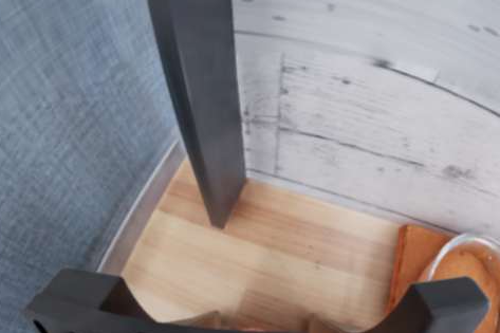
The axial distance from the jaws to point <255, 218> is 60 mm.
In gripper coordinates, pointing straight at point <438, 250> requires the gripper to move up.
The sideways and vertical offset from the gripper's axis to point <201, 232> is 47 mm to the left and 29 mm up.
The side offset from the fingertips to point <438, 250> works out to 124 mm to the right.
